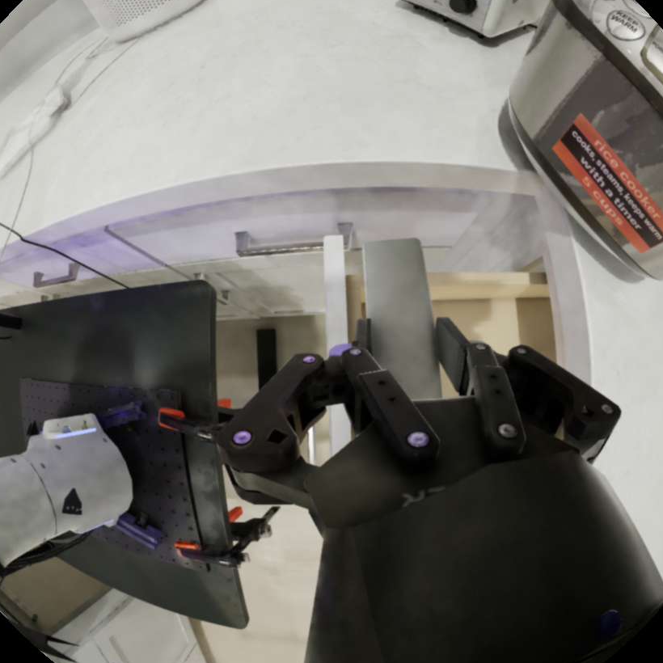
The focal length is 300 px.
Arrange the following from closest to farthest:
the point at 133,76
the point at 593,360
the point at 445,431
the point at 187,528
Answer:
the point at 445,431
the point at 593,360
the point at 133,76
the point at 187,528

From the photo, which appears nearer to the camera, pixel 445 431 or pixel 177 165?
pixel 445 431

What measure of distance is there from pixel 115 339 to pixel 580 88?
59.1 cm

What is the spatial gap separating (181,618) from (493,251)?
1798 millimetres

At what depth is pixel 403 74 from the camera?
21.3cm

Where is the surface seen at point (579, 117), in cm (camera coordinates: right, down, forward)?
(14.4, -12.1, 10.2)

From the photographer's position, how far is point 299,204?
0.300 m

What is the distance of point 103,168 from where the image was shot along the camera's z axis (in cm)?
22.2

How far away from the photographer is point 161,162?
0.215m

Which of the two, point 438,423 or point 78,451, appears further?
point 78,451

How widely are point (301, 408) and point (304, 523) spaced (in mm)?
1191

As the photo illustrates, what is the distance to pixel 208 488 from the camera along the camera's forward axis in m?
0.366

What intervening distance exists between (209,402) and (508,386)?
37.2 cm

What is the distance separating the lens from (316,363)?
0.118 metres

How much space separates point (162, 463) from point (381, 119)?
0.490 metres

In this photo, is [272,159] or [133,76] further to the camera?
[133,76]

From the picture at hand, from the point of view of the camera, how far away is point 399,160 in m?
0.201

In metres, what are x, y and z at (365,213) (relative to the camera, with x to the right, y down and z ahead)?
(0.039, -0.134, 0.326)

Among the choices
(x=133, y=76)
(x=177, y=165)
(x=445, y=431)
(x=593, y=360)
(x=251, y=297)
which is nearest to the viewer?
(x=445, y=431)

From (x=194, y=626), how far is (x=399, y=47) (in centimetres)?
225.1

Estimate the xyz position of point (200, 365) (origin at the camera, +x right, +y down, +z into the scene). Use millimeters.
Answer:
(-176, 47, 384)

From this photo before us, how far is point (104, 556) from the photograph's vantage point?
36.1cm

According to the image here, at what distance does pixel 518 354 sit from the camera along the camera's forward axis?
113mm
